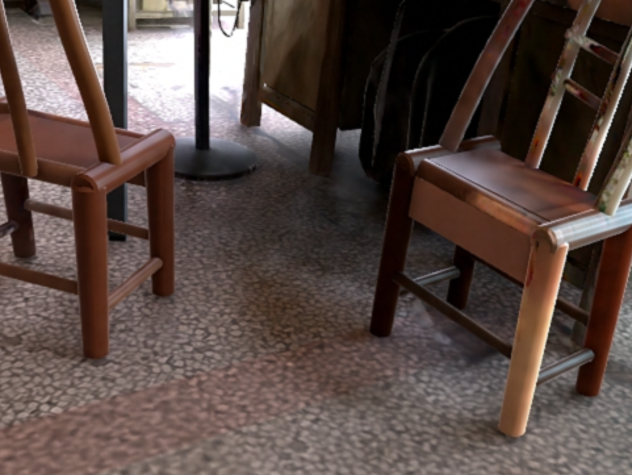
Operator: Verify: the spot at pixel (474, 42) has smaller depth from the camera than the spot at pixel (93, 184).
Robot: Nope.
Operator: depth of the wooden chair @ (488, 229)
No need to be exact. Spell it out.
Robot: Five feet.
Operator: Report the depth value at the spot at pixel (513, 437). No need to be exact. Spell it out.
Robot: Five feet.
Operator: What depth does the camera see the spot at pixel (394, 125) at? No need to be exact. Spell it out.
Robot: Eight feet.
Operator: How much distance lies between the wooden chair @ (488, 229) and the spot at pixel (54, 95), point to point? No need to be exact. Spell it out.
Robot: Six feet.
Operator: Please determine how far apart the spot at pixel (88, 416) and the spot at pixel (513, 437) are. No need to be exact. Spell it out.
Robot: Two feet.
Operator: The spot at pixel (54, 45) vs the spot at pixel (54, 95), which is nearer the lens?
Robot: The spot at pixel (54, 95).
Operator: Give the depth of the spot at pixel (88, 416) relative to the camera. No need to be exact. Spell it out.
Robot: Five feet.
